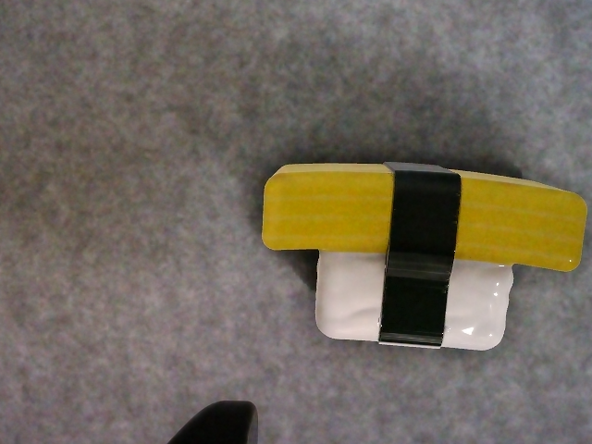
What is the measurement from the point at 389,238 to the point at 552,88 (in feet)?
0.139

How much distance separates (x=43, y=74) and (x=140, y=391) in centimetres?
5.7

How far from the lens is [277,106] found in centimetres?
10.8

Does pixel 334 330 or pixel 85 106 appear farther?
pixel 85 106

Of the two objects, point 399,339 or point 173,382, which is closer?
point 399,339

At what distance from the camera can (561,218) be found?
8.2 cm

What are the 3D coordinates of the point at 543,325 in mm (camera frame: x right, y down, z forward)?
(39, 16, 103)

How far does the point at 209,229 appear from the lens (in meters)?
0.108

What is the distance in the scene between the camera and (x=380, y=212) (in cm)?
8.3

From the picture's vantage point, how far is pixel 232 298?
0.108 meters

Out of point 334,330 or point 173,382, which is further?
point 173,382

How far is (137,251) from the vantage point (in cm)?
10.9

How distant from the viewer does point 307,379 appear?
106 mm

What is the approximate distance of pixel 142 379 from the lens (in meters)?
0.109

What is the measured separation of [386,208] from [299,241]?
0.040 feet

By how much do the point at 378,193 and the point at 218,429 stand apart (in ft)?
0.123

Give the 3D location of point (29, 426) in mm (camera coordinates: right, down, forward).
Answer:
(-45, 35, 110)

